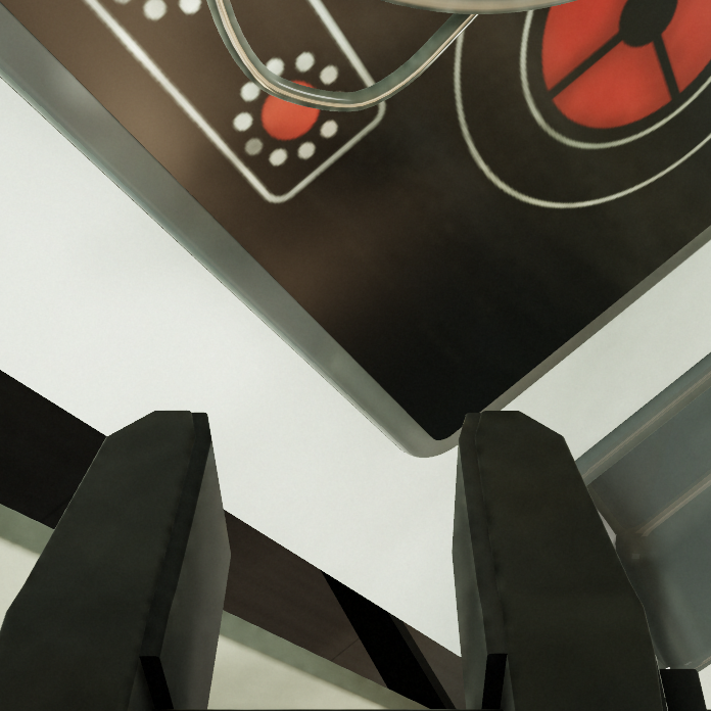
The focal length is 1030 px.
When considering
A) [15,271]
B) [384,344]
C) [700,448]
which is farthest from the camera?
[700,448]

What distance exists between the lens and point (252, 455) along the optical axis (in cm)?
24.6

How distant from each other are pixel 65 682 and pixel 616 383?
23.2 centimetres

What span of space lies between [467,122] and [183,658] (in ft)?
0.433

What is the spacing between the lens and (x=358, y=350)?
0.233 metres

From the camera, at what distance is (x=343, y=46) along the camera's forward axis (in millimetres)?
182

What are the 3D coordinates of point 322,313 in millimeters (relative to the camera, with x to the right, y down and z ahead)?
(-7, -9, 220)

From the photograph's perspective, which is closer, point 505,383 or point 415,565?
point 505,383

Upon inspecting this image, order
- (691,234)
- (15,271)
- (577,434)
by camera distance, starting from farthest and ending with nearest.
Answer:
(577,434), (691,234), (15,271)

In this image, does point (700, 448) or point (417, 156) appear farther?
point (700, 448)

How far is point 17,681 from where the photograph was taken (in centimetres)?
9.3

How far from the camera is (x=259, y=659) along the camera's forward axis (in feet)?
1.752

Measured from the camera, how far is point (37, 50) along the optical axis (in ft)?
0.523

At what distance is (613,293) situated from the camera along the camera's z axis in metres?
0.264

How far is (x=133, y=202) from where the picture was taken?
18.8cm

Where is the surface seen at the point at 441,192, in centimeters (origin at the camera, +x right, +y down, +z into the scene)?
(1.8, -3.4, 21.4)

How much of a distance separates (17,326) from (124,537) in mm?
97

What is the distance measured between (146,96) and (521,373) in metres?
0.132

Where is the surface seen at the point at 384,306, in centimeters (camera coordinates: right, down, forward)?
(0.6, -1.1, 22.8)

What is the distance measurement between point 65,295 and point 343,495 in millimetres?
106

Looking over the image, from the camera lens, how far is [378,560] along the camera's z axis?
0.302m

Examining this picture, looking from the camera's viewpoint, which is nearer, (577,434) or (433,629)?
(577,434)

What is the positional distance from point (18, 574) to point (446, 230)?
0.267 metres
